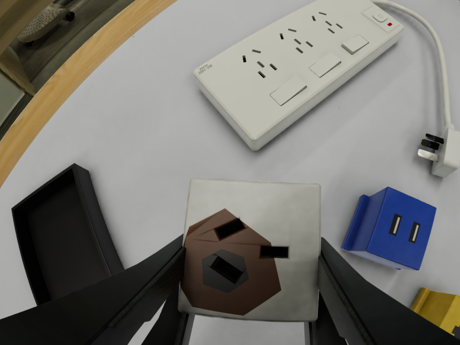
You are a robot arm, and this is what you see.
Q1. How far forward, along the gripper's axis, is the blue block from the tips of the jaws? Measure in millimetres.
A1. 54 mm

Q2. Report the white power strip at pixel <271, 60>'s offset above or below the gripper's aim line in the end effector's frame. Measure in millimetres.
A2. up: 56 mm

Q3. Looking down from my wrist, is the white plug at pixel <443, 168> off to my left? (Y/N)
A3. N

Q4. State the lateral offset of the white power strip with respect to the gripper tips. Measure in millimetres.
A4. right: 7 mm

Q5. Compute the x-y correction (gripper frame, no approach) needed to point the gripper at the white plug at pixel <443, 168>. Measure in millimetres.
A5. right: 153 mm and down: 16 mm

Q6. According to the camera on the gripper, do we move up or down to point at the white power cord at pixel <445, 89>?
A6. up

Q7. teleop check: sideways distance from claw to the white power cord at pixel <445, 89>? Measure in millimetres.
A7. right: 182 mm

